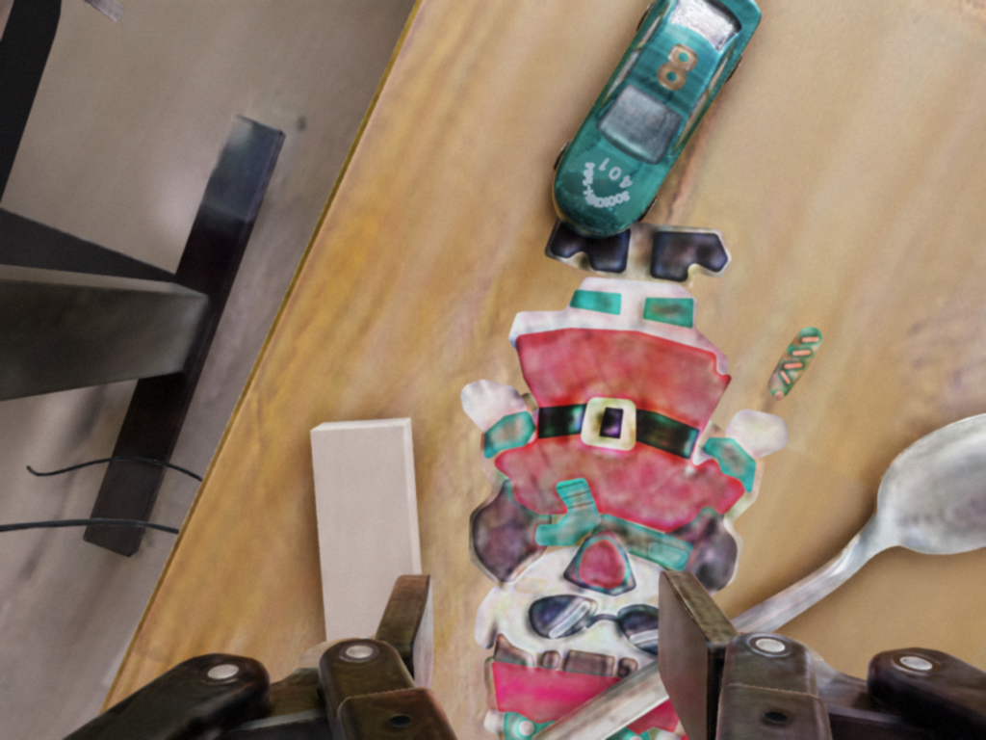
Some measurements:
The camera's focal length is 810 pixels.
How much further along its pointing direction must the tool tip go to reach the level of the metal spoon at x=930, y=495? Reply in plain English.
Close to 0.055 meters.
What distance along the pointing axis separates the jaws from the green toy car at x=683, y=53? Reply in plain English.
Estimated 0.040 meters.
gripper-frame offset to pixel x=433, y=237? Reply in plain English.
Shift 0.027 meters left, 0.082 meters up and 0.060 meters forward.
Relative to where the hand is now, is the metal spoon at x=930, y=495 left or right? Reply in plain English.
Pretty sure it's right.
Estimate the distance between the fingertips and pixel x=598, y=658. Reply in plain English.
0.070 meters.
side-to-side offset of the green toy car from fingertips
Reply in plain English.
My estimate is 0.036 meters right.
sideways offset pixel x=899, y=594 vs gripper
Reply in plain English.
0.102 meters right or so.
From the fingertips, how far forward (along the gripper axis) is pixel x=899, y=594? Reply in plain English.
Around 0.057 meters to go.
